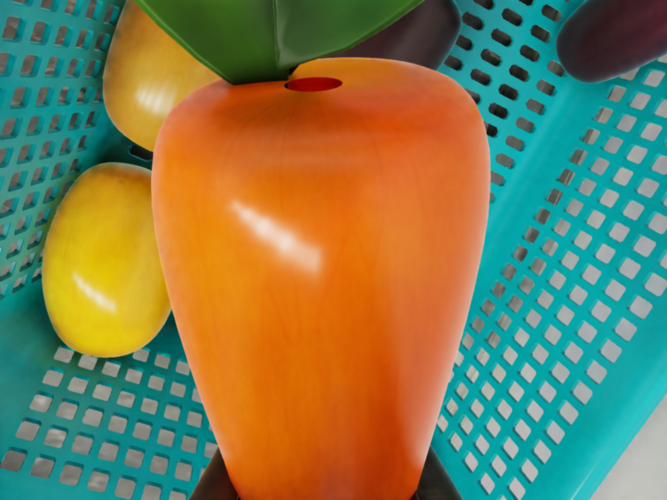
[INFO] closer to viewer the point at (473, 448) vs the teal vegetable basket near (603, 415): the teal vegetable basket near (603, 415)
[INFO] the point at (222, 422) vs the point at (529, 288) farther: the point at (529, 288)
[INFO] nearest pick (the point at (63, 253), the point at (479, 68)): the point at (63, 253)
[INFO] the point at (398, 420) depth value: 6 cm
[INFO] camera-to-point at (567, 92) distance: 28 cm
